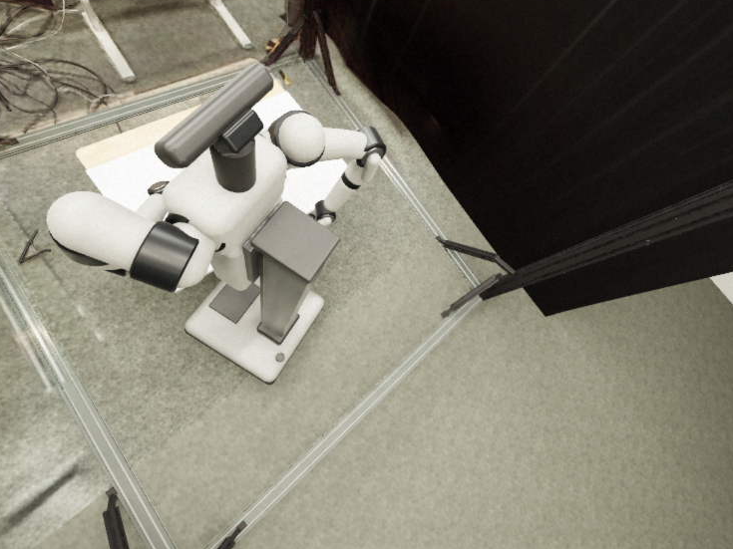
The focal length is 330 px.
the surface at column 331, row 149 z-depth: 0.75 m.
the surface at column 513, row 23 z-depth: 1.58 m.
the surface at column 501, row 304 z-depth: 2.17 m.
